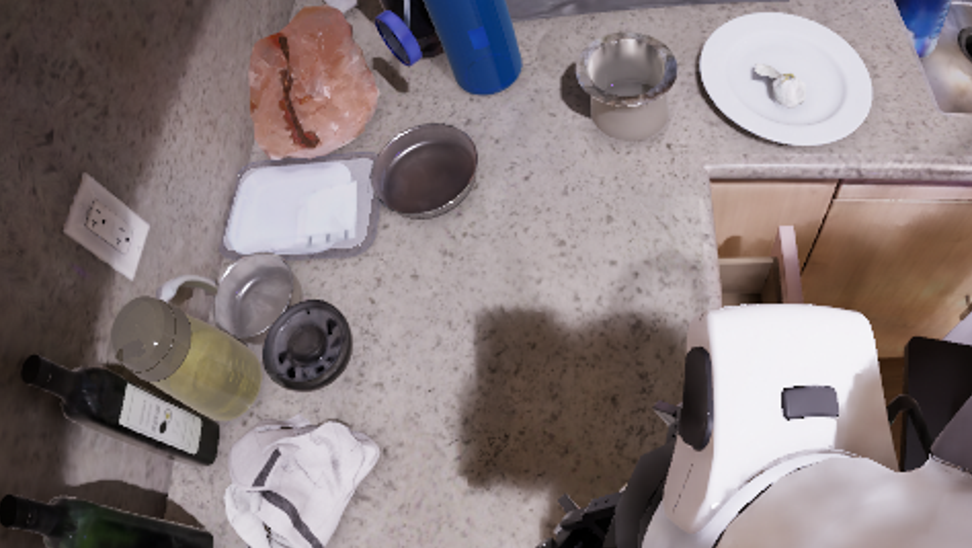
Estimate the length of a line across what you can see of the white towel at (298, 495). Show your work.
Actual size ≈ 13.1 cm
Endpoints: (229, 454), (340, 521)
Size in pixels = √((340 - 229)² + (521 - 454)²) = 130 px
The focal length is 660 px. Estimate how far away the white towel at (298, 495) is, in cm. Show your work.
Depth = focal length × actual size / size in pixels = 660 × 13.1 / 130 = 66.5 cm
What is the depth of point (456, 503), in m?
0.63
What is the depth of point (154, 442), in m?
0.64
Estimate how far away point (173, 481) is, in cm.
74.6
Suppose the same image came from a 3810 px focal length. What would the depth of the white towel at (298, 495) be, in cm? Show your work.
Depth = focal length × actual size / size in pixels = 3810 × 13.1 / 130 = 383.9 cm
